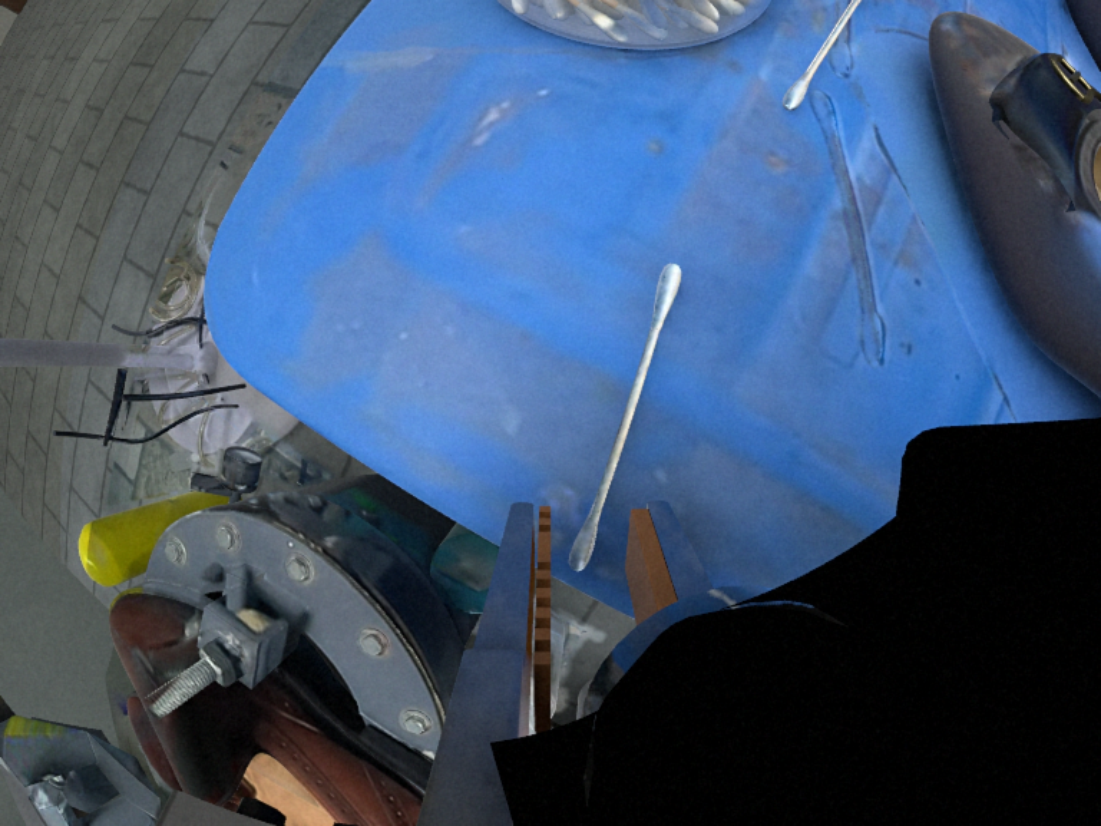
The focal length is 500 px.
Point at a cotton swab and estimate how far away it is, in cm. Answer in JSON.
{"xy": [660, 311], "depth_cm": 10.1}
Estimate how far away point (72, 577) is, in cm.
72.2
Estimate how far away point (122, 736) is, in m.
0.320
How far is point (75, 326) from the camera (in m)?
0.687
